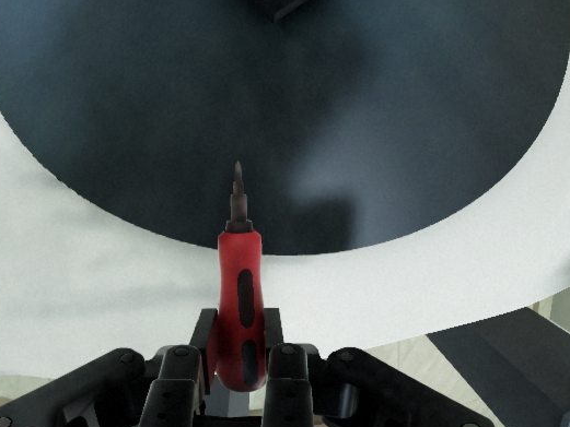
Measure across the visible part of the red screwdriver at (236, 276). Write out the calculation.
Real size ≈ 1.7 cm
Endpoints: (219, 276), (260, 276)
Apparent size = 260 - 219 = 41 px
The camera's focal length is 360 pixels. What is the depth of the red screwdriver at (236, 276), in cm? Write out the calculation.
Depth = focal length · real size / apparent size = 360 · 1.7 / 41 = 14.9 cm
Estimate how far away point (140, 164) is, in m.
0.181
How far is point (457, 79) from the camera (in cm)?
17.6
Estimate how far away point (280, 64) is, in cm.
17.3
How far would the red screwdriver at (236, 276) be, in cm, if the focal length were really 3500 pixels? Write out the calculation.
Depth = focal length · real size / apparent size = 3500 · 1.7 / 41 = 145.1 cm
